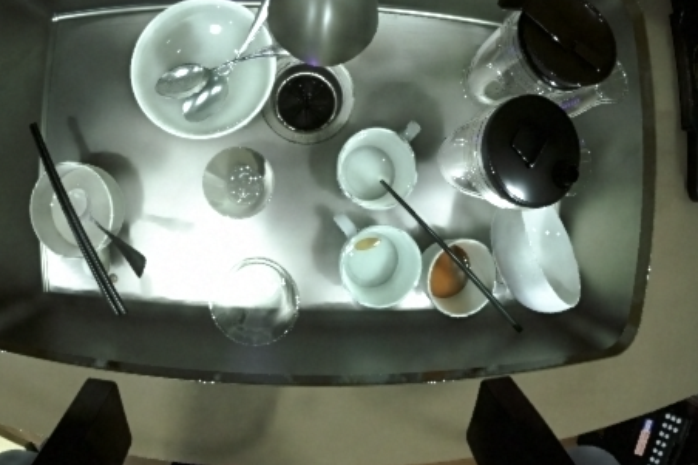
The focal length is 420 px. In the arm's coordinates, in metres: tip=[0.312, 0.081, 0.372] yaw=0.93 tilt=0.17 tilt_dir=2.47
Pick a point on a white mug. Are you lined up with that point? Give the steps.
White mug: at (372, 277)
Where the gripper would land: (292, 222)
Error right in the picture ≈ 0.098 m
Error up in the picture ≈ -0.065 m
Picture right, in the arm's axes = (cos(yaw), sin(yaw)) = (cos(0.93), sin(0.93)) = (0.598, 0.802)
Picture up, in the arm's axes = (-sin(yaw), cos(yaw)) = (-0.802, 0.598)
Move = error right × picture right + error up × picture up = 0.098 × (0.598, 0.802) + (-0.065) × (-0.802, 0.598) = (0.111, 0.040) m
Goal = tip + move = (0.312, 0.081) + (0.111, 0.040) = (0.423, 0.121) m
Length of the move = √(0.111² + 0.040²) = 0.118 m
Lined up (within 0.02 m)? 0.118 ≥ 0.02, so no
